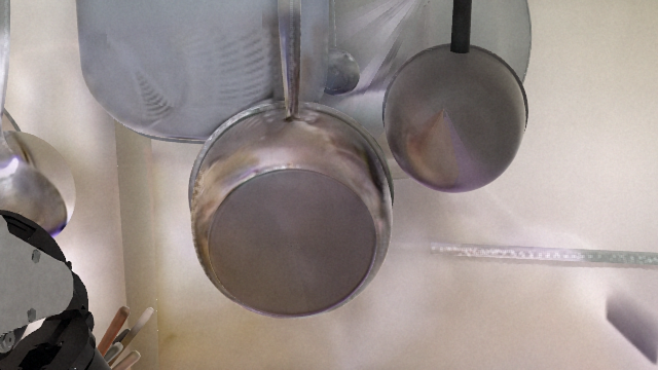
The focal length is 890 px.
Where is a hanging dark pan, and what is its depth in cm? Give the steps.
Pixel: (443, 148)
Edge pixels: (407, 174), (501, 58)
Size in pixels = √((501 − 407)² + (174 − 58)²) = 149 px
True size ≈ 11.8 cm
Distance from the camera = focal length × true size / size in pixels = 890 × 11.8 / 149 = 70.5 cm
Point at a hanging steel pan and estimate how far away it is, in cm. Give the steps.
Pixel: (293, 238)
Edge pixels: (219, 126), (392, 217)
Size in pixels = √((392 − 219)² + (217 − 126)²) = 195 px
True size ≈ 15.5 cm
Distance from the camera = focal length × true size / size in pixels = 890 × 15.5 / 195 = 70.7 cm
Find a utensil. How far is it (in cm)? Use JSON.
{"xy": [124, 365], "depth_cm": 80.4}
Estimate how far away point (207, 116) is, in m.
0.706
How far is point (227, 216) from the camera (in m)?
0.643
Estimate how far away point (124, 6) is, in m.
0.690
